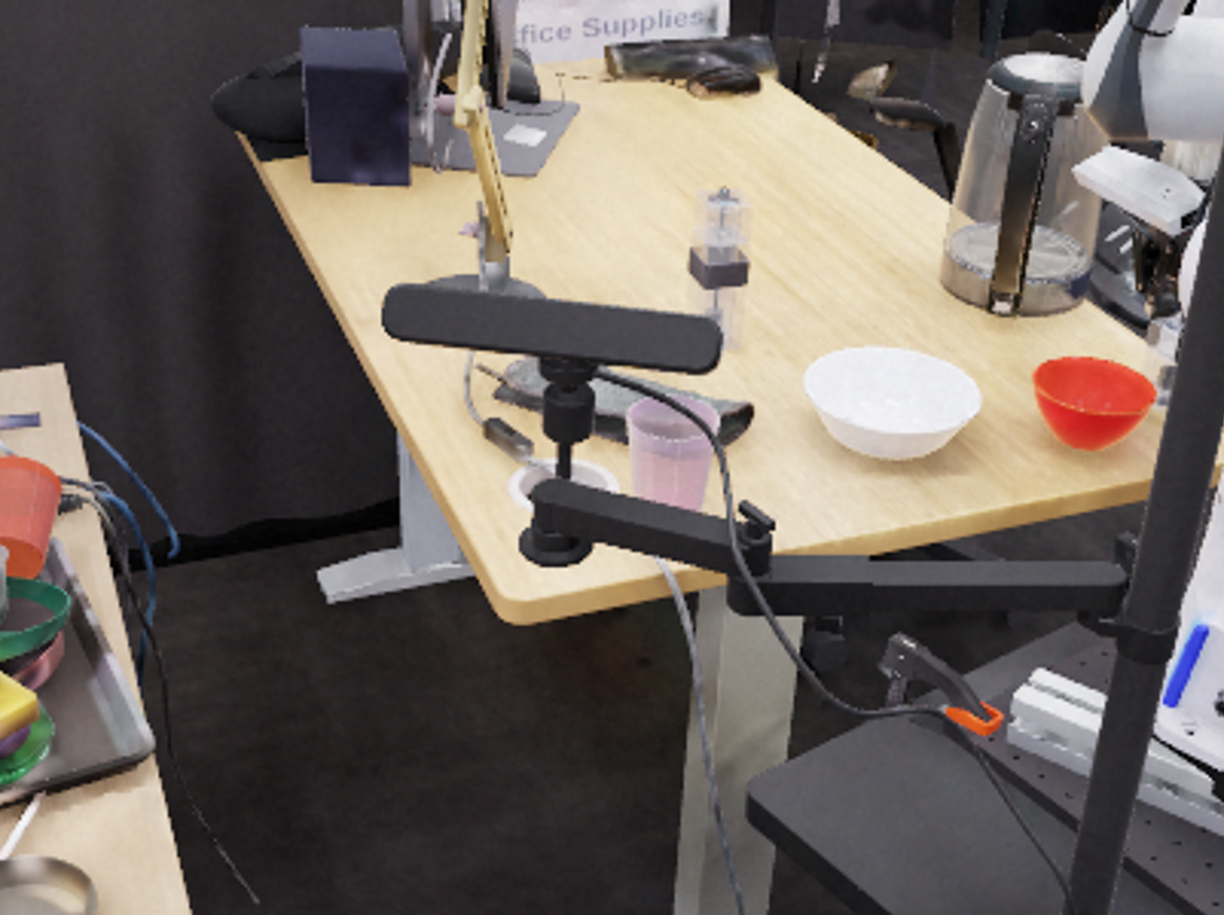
Hey, how wide's the red bowl at 1121,394? Answer in feet.
=> The red bowl at 1121,394: about 0.4 feet.
camera to the white bowl at 868,388 distance pls
Answer in feet.
=> I'd say 5.0 feet.
Need depth of the red cup at 7,513 from the camera. Answer in feet.
=> About 4.3 feet.
